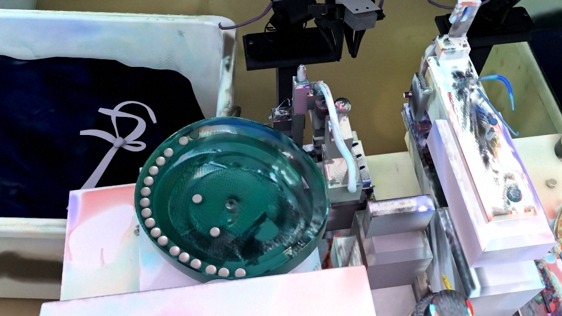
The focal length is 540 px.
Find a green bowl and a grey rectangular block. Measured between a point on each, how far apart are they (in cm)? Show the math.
Green bowl: at (258, 178), depth ≈ 89.2 cm
Grey rectangular block: at (397, 226), depth ≈ 84.3 cm
Offset across the image ≈ 23.3 cm
Depth offset = 89.2 - 84.3 = 4.9 cm
Total distance = √(offset across the image² + depth offset²) = √(23.3² + 4.9²) = 23.8 cm
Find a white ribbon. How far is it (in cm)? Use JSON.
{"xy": [140, 128], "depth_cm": 150.6}
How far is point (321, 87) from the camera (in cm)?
80.5
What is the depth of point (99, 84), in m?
1.603
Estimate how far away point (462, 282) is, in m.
0.769
